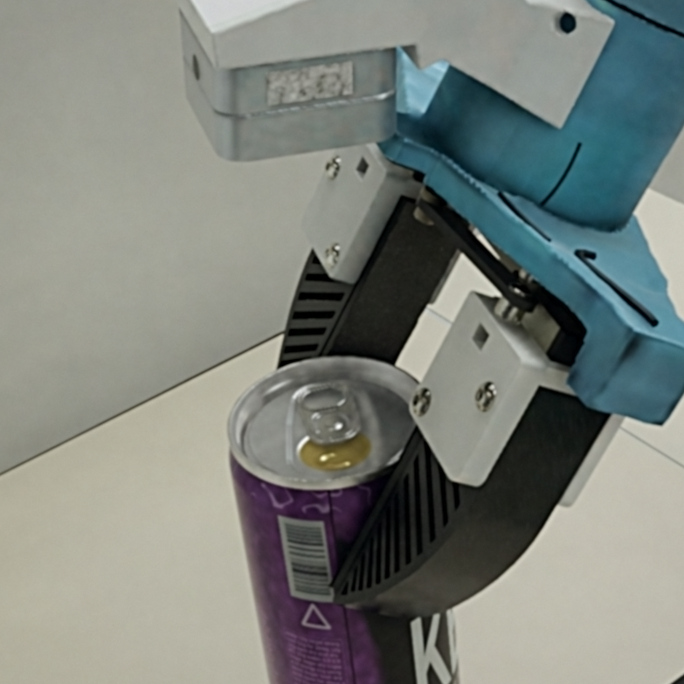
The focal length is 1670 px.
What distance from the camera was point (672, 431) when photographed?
0.74m

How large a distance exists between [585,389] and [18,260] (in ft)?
1.41

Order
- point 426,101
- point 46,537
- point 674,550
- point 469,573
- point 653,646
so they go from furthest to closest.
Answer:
1. point 46,537
2. point 674,550
3. point 653,646
4. point 426,101
5. point 469,573

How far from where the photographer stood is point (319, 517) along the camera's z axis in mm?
420

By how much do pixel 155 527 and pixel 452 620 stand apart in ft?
0.92

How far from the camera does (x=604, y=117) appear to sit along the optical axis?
378 millimetres

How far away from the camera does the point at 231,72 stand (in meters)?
0.35

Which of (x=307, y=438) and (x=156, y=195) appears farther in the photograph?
(x=156, y=195)

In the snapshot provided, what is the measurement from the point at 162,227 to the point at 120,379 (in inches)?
3.04

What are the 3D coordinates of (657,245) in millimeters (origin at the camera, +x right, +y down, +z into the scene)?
(165, -50, 874)

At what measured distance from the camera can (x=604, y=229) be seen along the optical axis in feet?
1.30

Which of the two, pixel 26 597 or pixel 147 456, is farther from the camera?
pixel 147 456

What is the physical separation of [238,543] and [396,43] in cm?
38.8

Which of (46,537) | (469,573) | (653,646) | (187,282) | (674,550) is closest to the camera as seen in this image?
(469,573)

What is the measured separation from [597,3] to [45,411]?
18.23 inches

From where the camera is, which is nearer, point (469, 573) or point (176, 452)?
point (469, 573)

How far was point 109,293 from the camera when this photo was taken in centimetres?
77.1

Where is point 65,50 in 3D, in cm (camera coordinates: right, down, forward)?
(-11.7, -12.3, 70.6)

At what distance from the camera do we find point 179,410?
799 millimetres

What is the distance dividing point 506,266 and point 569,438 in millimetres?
43

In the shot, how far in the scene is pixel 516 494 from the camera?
0.38 metres

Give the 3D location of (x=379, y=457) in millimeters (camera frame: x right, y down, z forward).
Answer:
(10, 30, 427)

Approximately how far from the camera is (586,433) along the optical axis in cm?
37.9
